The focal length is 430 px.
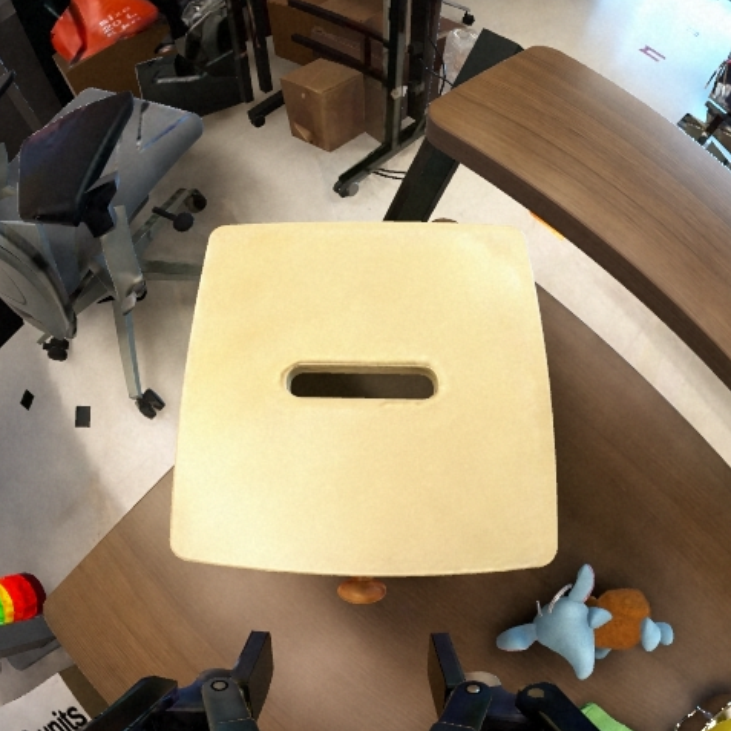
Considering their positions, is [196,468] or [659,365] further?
[659,365]

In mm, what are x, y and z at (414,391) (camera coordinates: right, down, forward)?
(30, 16, 263)

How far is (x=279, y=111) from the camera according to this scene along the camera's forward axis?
1.316 m

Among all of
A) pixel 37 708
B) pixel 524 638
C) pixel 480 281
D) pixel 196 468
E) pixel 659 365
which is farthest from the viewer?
pixel 659 365

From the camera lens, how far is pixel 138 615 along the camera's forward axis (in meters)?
0.228

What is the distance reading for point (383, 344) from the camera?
0.554ft

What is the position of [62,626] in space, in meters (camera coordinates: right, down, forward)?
(-0.221, 0.194, 0.220)

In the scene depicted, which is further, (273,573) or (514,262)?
(273,573)

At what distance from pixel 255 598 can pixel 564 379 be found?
251 mm

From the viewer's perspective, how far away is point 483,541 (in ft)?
0.475

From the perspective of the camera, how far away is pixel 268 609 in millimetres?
233

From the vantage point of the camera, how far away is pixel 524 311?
172 millimetres

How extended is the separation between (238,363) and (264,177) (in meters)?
1.220

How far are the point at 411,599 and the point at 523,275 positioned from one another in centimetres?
19.6

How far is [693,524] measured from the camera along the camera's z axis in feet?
0.791

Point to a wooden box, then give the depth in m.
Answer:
(443, 400), 0.161 m

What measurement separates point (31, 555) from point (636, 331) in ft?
5.867

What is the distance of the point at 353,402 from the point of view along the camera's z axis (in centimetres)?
16.2
